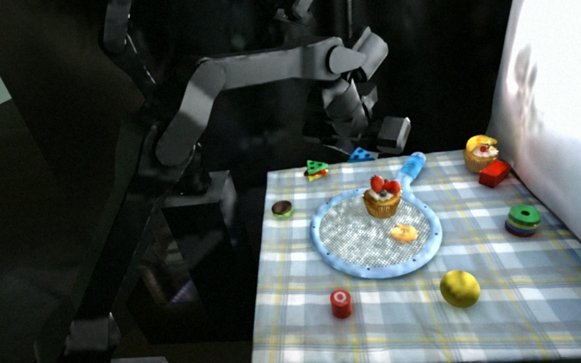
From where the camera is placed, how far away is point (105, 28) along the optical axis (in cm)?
59.6

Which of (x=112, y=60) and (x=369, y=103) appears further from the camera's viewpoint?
(x=112, y=60)

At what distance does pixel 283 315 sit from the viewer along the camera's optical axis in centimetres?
50.8

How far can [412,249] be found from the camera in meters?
0.58

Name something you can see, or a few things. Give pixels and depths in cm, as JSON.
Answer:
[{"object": "blue triangle", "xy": [356, 156], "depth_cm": 67.9}, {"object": "yellow ball", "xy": [458, 285], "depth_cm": 45.6}, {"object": "cupcake", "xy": [478, 154], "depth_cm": 70.8}, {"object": "round cookie", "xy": [410, 234], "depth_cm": 58.0}, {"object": "blue racket", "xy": [416, 165], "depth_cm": 74.6}, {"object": "red rectangular block", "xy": [502, 168], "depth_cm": 68.1}]

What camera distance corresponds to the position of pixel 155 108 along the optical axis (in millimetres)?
392

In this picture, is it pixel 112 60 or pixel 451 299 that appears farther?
pixel 112 60

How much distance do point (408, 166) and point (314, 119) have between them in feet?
0.82

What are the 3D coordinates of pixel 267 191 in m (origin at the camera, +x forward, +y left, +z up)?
(0.786, 0.053, -0.023)

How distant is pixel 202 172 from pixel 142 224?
44.7 centimetres

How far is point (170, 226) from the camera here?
82.8 cm

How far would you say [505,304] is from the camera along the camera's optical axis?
0.47 meters

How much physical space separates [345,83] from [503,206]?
389 millimetres

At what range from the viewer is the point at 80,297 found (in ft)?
1.18

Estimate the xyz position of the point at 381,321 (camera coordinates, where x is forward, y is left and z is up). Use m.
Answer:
(0.478, -0.127, -0.194)

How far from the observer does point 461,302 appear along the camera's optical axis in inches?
17.91

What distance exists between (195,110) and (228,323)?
2.818 ft

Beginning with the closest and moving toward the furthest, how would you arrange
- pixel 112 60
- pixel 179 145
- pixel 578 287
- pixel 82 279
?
1. pixel 179 145
2. pixel 82 279
3. pixel 578 287
4. pixel 112 60
